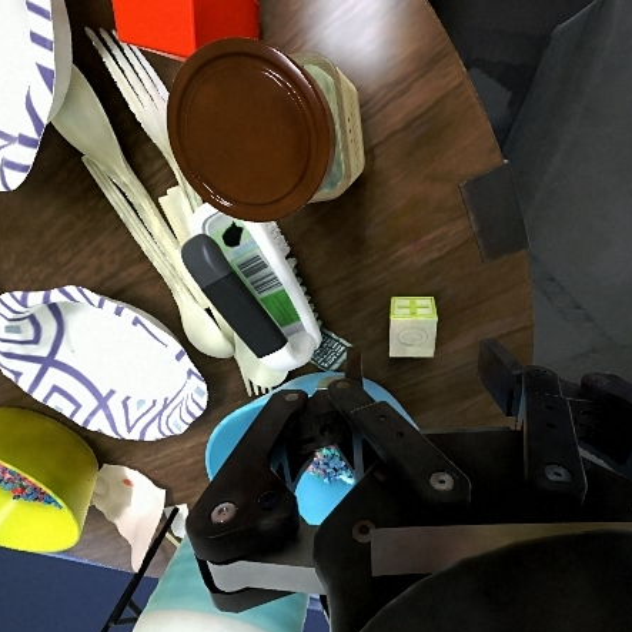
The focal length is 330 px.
1. Does a 60 mm opening suffice to grasp the toy block near (x=408, y=323) across its width?
Options: No | Yes
Yes
2. Roughly how far is the crumpled white paper near (x=123, y=487) from the scrub brush near (x=263, y=313) in the actual scene?
Options: 187 mm | 351 mm
351 mm
3. Quick check: how far is the disposable utensil near (x=89, y=127) from the white patterned bowl near (x=62, y=334)?
Options: 345 mm | 703 mm | 169 mm | 83 mm
169 mm
